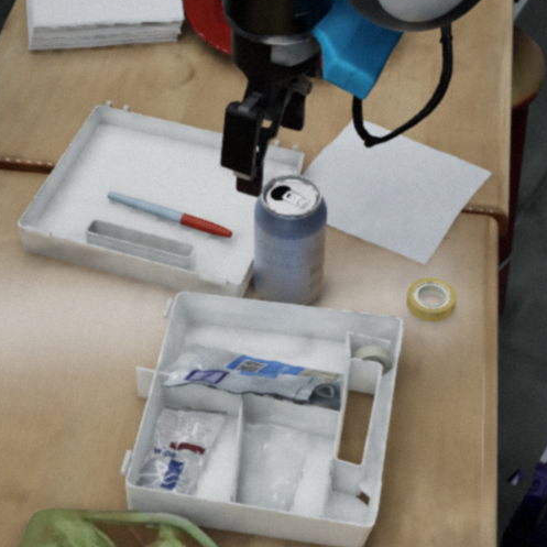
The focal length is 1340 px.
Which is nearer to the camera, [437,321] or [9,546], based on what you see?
[9,546]

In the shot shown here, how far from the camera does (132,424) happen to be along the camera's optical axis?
1.159m

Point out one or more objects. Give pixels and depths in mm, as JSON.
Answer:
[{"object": "yellow tape roll", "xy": [449, 306], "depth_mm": 1245}, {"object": "sachet", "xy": [167, 468], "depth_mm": 1111}, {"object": "drink can", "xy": [287, 248], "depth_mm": 1190}, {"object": "translucent packet", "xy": [294, 449], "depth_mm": 1135}]

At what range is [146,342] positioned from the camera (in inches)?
48.23

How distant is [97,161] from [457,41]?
1.501 ft

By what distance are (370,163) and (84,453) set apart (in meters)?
0.459

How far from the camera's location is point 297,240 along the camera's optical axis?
1184mm

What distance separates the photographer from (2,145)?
141.5 cm

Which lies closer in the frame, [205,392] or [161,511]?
[161,511]

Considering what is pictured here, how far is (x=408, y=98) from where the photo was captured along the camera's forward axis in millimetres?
1482

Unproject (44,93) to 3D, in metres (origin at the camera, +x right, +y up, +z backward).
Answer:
(-0.253, 0.200, -1.478)

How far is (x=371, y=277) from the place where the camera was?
1287 mm

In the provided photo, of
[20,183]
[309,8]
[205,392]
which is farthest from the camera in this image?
[20,183]

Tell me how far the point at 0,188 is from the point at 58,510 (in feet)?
1.382

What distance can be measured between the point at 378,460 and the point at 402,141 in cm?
43.6

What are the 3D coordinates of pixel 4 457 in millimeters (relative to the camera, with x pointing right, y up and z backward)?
(-228, -156, -1133)

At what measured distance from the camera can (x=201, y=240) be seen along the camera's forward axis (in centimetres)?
131.3

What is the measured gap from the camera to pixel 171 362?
1188mm
